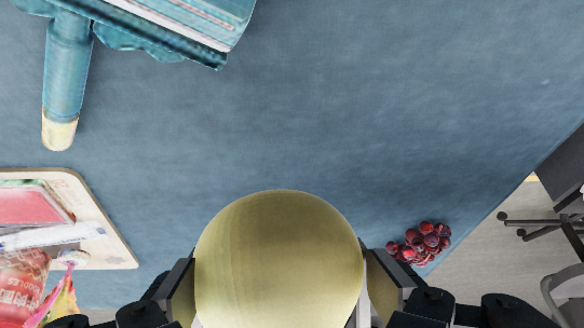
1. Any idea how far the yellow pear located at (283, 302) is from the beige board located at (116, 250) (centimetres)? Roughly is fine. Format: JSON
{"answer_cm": 45}
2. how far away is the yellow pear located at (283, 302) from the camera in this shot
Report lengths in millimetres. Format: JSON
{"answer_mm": 122}
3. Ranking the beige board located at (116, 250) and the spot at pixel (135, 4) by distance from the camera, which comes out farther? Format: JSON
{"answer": "beige board located at (116, 250)"}
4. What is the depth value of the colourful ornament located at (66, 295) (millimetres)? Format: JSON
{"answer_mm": 449}
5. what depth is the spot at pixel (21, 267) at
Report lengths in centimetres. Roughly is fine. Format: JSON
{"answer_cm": 43}
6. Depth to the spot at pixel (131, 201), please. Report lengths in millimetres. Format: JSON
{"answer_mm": 397}
